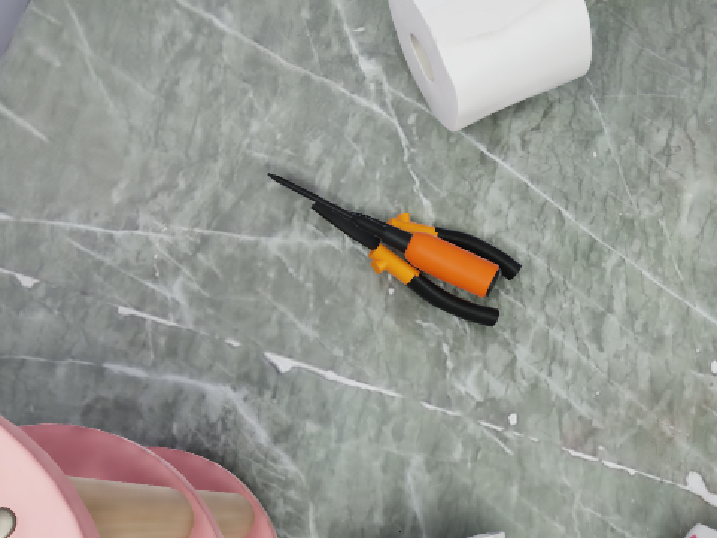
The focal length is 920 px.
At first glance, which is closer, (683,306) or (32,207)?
(683,306)

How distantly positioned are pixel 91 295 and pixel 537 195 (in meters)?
0.325

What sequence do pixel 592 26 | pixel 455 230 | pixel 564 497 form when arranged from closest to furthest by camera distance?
pixel 564 497
pixel 455 230
pixel 592 26

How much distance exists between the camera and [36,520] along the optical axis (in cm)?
26.4

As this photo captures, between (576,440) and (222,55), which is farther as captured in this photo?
(222,55)

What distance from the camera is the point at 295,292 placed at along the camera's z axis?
2.127 feet

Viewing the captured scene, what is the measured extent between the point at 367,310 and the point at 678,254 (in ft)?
0.731

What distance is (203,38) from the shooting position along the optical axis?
70.6 centimetres

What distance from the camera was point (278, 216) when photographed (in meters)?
0.664

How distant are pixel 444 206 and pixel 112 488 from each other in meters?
0.382

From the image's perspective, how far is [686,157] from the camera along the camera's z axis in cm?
65.7

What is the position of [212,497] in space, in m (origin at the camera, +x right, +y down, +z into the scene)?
(-0.076, 0.119, 0.484)

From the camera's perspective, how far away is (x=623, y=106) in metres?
0.670

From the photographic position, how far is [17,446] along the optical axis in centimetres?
27.0

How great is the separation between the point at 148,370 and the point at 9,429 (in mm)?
370

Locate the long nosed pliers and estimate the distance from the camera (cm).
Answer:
(404, 274), 63.2 cm

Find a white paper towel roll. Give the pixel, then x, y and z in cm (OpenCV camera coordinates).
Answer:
[489,48], at (8.3, -14.0, 58.2)

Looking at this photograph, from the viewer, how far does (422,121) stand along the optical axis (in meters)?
0.677

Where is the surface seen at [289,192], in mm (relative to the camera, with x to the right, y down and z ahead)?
(-50, -55, 669)
